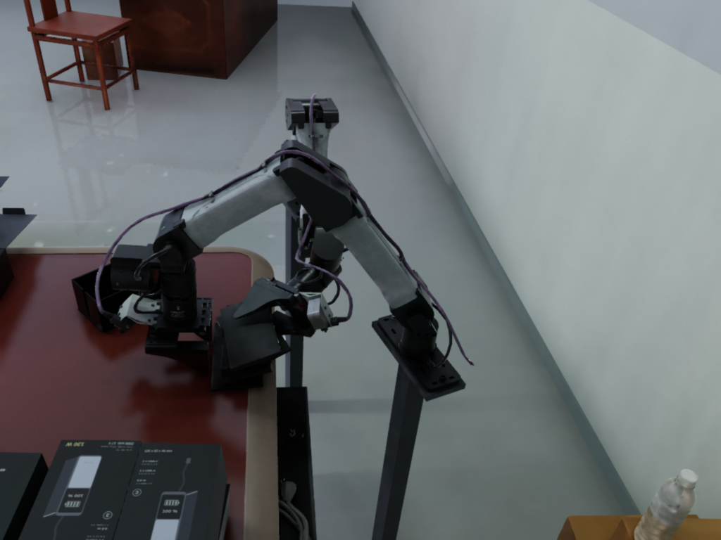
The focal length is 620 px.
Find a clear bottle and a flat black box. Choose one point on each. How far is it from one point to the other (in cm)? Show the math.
Clear bottle: at (655, 524), depth: about 119.8 cm
Flat black box: at (234, 375), depth: about 106.6 cm
Gap in the image plane: about 84.1 cm
Depth gap = 119.8 - 106.6 = 13.2 cm
Total distance = sqrt(gap in the image plane^2 + depth gap^2) = sqrt(84.1^2 + 13.2^2) = 85.1 cm
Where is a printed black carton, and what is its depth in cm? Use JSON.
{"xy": [74, 484], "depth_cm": 74.2}
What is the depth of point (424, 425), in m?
2.046
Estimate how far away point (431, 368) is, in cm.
110.9
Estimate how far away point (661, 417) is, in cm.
166.5
